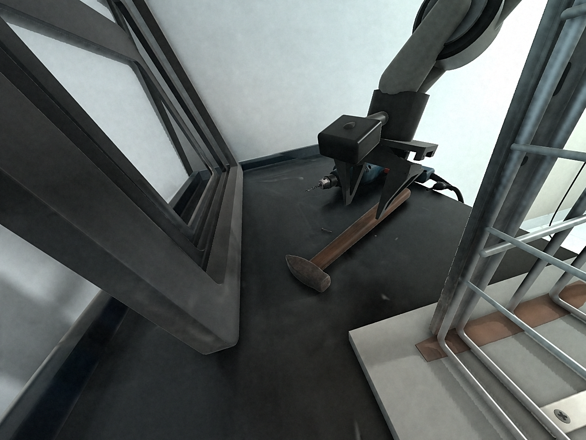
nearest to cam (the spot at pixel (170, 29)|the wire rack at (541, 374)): wire rack at (541, 374)
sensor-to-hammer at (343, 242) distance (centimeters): 30.1
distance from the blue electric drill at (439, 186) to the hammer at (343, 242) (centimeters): 27.0
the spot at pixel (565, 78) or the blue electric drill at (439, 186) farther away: blue electric drill at (439, 186)
